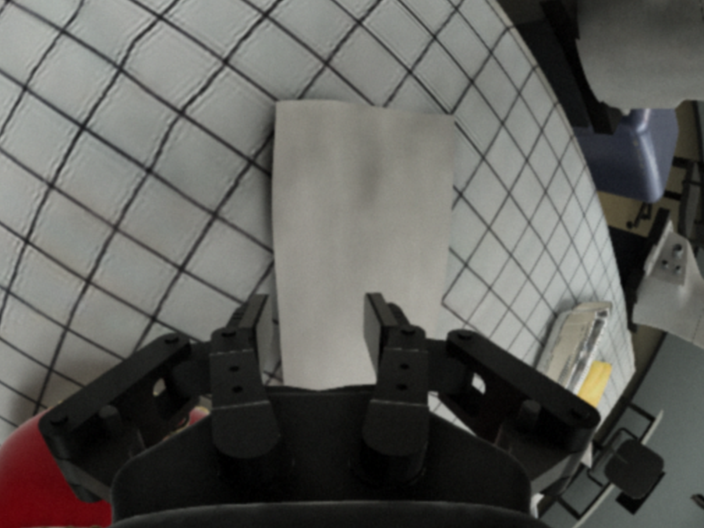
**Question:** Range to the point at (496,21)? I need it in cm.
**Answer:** 23.1

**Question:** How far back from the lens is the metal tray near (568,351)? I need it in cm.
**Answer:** 44.8

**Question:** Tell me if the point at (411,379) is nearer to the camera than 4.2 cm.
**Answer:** no

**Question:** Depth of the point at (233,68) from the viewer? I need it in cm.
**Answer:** 16.7

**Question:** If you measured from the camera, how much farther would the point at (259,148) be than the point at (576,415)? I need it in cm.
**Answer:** 12.3

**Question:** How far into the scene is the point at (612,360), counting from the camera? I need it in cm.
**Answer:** 60.6

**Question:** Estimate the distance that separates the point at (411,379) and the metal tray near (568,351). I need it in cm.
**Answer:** 49.4

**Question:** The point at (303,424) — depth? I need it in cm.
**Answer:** 7.1

